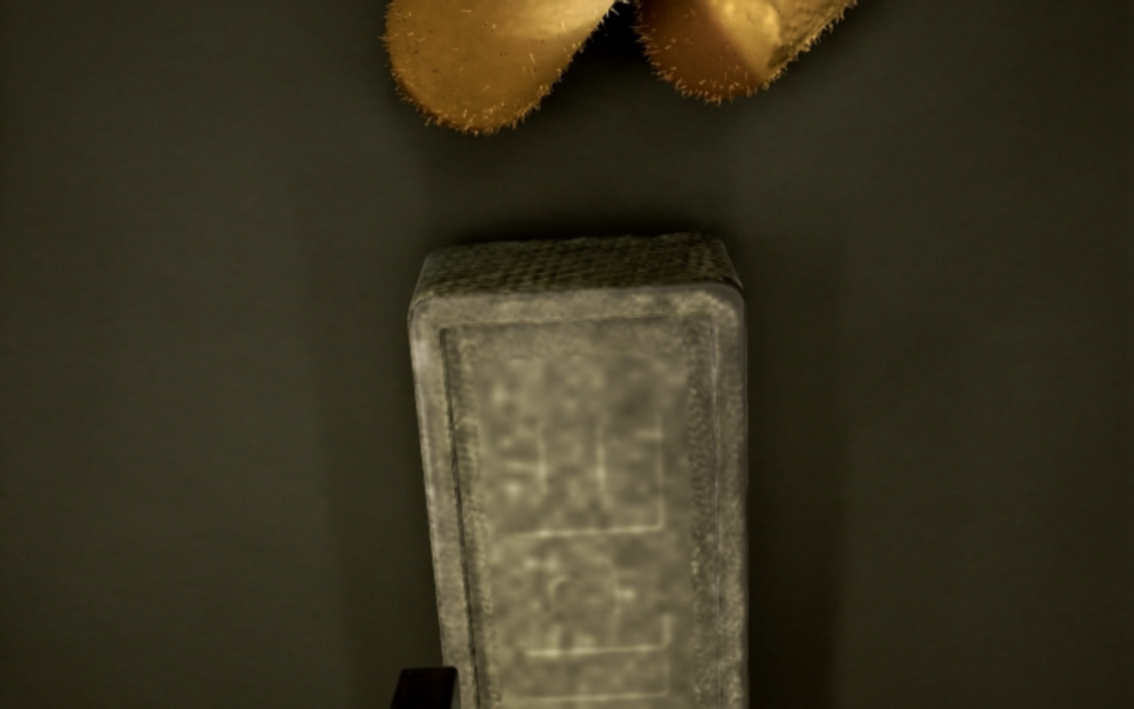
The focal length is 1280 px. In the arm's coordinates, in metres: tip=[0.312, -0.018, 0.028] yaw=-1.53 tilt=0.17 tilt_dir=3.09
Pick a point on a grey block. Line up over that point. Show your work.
Grey block: at (561, 414)
Spot straight below the gripper: (727, 451)
Offset right in the picture ≈ -0.029 m
Offset up in the picture ≈ 0.022 m
Picture right, in the arm's axes = (cos(yaw), sin(yaw)) = (cos(-1.53), sin(-1.53)) = (0.041, -0.999)
Picture up, in the arm's axes = (-sin(yaw), cos(yaw)) = (0.999, 0.041)
Move = offset right × picture right + offset up × picture up = -0.029 × (0.041, -0.999) + 0.022 × (0.999, 0.041) = (0.021, 0.030) m
Target = tip + move = (0.312, -0.018) + (0.021, 0.030) = (0.333, 0.012) m
Length of the move = √(0.021² + 0.030²) = 0.037 m
Lined up already (within 0.02 m)? 0.037 ≥ 0.02, so no
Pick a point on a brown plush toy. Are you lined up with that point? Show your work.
Brown plush toy: at (452, 71)
Spot straight below the gripper: (727, 451)
Offset right in the picture ≈ -0.042 m
Offset up in the picture ≈ 0.074 m
Picture right, in the arm's axes = (cos(yaw), sin(yaw)) = (cos(-1.53), sin(-1.53)) = (0.041, -0.999)
Picture up, in the arm's axes = (-sin(yaw), cos(yaw)) = (0.999, 0.041)
Move = offset right × picture right + offset up × picture up = -0.042 × (0.041, -0.999) + 0.074 × (0.999, 0.041) = (0.072, 0.045) m
Target = tip + move = (0.312, -0.018) + (0.072, 0.045) = (0.384, 0.027) m
Length of the move = √(0.072² + 0.045²) = 0.085 m
Lined up (within 0.02 m)? 0.085 ≥ 0.02, so no
